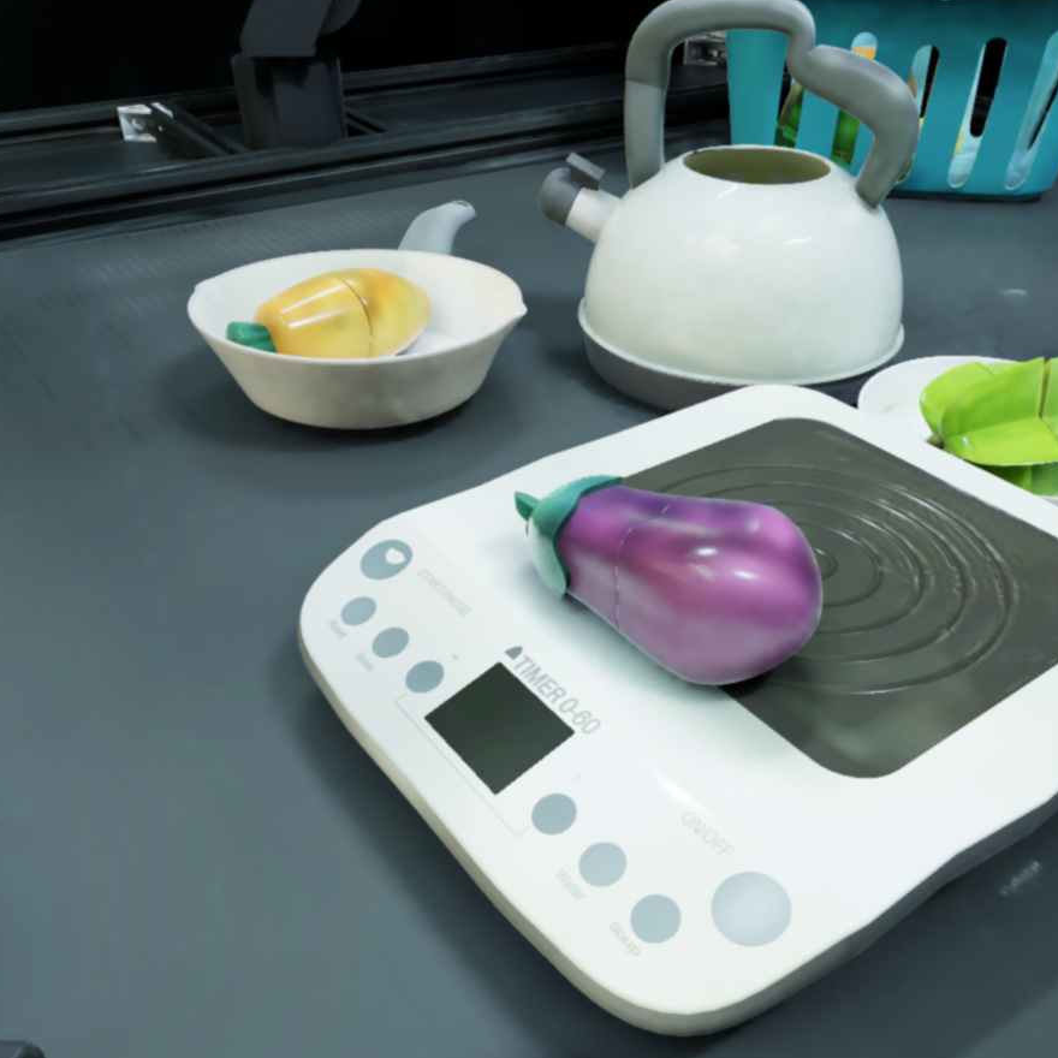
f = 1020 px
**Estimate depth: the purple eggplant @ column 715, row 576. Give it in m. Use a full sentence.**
The purple eggplant @ column 715, row 576 is at a depth of 0.194 m.

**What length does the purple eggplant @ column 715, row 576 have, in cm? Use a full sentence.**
The physical length of the purple eggplant @ column 715, row 576 comes to roughly 6.5 cm.

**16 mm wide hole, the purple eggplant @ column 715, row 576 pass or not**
Nope

